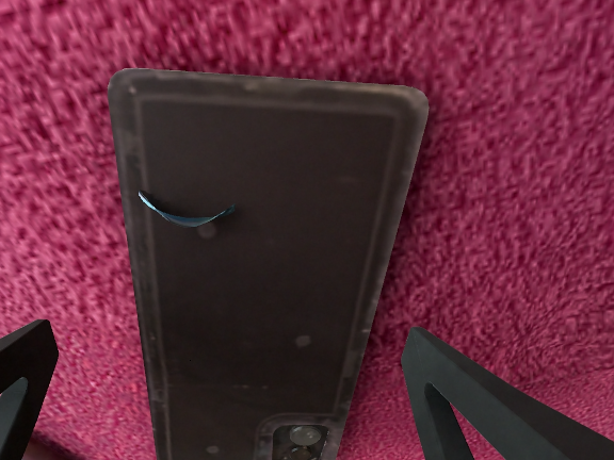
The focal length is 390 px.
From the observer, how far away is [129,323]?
0.131 m

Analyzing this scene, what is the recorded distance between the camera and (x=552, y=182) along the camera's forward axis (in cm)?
11.9

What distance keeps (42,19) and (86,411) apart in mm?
145

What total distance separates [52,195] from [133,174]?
0.034 meters

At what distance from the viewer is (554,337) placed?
15.4cm

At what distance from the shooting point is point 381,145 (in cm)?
9.7

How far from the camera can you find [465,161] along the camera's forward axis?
11.3 centimetres

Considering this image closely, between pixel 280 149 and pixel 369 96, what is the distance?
0.024m

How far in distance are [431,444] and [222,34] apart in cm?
11.2

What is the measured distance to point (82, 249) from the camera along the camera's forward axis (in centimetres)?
11.5

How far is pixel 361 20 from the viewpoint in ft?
0.299

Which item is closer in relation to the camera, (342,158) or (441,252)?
(342,158)

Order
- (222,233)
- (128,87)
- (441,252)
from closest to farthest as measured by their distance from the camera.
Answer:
(128,87)
(222,233)
(441,252)

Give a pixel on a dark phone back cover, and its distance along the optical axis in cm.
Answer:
(335, 173), 9.9 cm

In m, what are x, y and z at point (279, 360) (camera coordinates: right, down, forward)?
(-0.010, 0.044, 0.130)

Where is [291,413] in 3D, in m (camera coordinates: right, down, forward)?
(-0.006, 0.069, 0.145)

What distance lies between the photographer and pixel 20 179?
10.2cm

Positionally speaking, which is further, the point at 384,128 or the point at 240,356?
the point at 240,356
